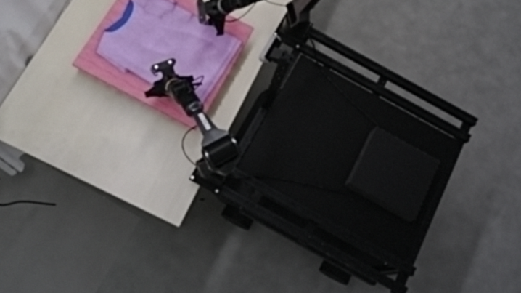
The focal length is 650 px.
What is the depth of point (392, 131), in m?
2.402
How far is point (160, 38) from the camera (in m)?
2.265
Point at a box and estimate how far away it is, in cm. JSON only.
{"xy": [384, 164], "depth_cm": 228.1}
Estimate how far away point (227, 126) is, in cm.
230.5
